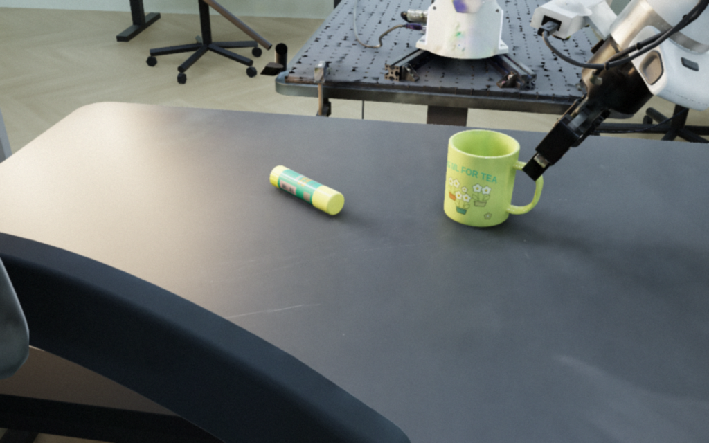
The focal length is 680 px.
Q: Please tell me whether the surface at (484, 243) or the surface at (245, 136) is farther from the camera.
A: My answer is the surface at (245, 136).
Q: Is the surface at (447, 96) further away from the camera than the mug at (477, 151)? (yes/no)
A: Yes.
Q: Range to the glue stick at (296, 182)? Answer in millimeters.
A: The camera is 893mm from the glue stick at (296, 182).
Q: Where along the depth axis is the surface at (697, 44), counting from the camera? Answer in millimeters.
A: Looks like 637mm.
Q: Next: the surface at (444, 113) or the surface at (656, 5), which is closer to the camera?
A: The nearer one is the surface at (656, 5).
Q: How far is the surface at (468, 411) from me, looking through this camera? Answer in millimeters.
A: That's 583mm.
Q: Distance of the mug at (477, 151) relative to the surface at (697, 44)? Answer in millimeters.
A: Roughly 305mm.
